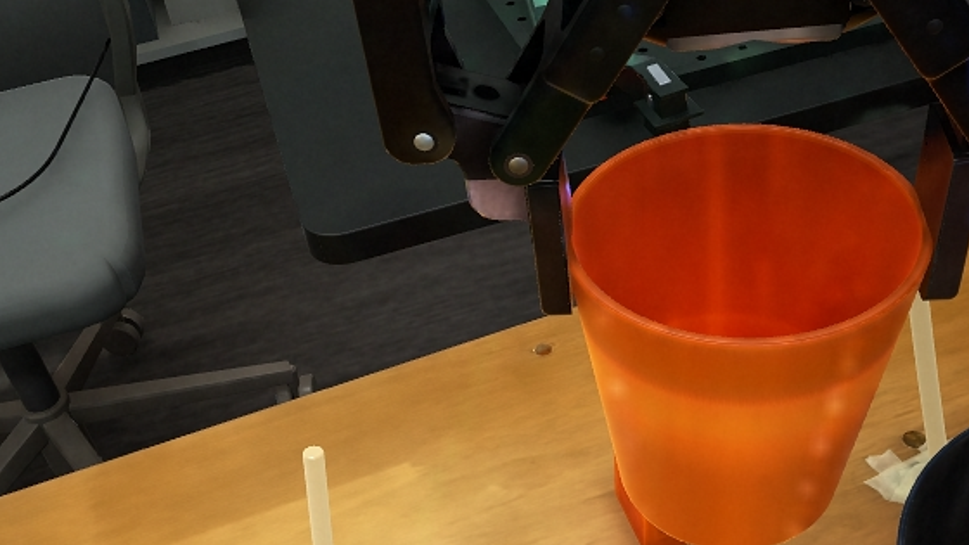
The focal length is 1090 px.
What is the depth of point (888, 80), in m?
0.599
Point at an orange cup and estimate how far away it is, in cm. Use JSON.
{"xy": [760, 293], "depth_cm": 28.4}
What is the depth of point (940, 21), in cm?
18.0
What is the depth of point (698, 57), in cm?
62.5
